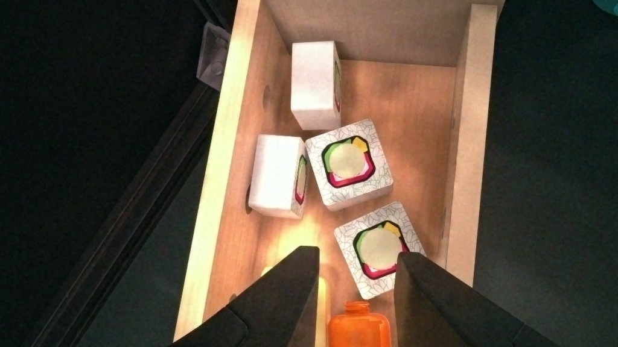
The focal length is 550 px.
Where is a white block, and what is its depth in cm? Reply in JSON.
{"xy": [277, 173], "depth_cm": 26.5}
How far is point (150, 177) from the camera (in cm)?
31.5
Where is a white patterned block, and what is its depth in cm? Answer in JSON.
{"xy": [372, 247], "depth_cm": 26.4}
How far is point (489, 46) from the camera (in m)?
0.229
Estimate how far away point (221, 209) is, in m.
0.233
